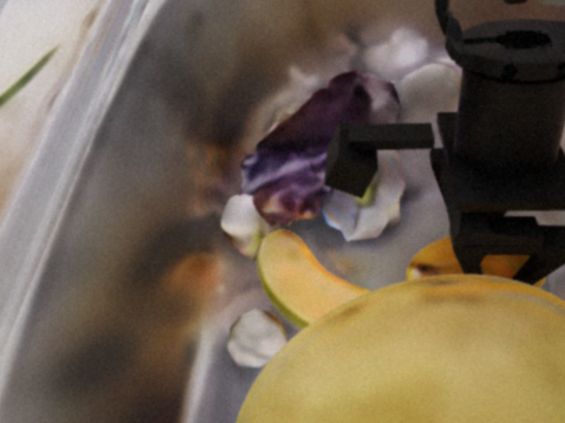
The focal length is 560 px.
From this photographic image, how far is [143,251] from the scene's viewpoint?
14.09 inches

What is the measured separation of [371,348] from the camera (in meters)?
0.247

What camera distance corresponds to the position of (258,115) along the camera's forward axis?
0.516 m

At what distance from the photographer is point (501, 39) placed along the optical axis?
29.3 centimetres

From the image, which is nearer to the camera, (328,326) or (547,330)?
(547,330)

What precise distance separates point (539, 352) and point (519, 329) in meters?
0.013

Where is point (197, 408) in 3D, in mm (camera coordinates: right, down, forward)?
(-59, 141, 390)

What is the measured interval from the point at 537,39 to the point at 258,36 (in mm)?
246

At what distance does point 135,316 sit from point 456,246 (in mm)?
196

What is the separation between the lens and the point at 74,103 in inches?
13.43

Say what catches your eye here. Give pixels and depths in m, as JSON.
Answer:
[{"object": "vegetable scrap", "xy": [236, 214], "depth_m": 0.449}, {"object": "purple vegetable scraps", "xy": [279, 174], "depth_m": 0.463}]

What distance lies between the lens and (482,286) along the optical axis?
270 mm

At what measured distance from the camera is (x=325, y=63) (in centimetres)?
50.3

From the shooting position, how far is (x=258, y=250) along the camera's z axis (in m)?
0.436

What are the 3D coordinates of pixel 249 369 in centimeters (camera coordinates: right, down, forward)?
(-2.4, 12.0, 41.6)

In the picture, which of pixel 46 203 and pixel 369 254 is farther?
pixel 369 254

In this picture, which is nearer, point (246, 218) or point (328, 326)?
point (328, 326)

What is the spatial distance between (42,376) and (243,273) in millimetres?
205
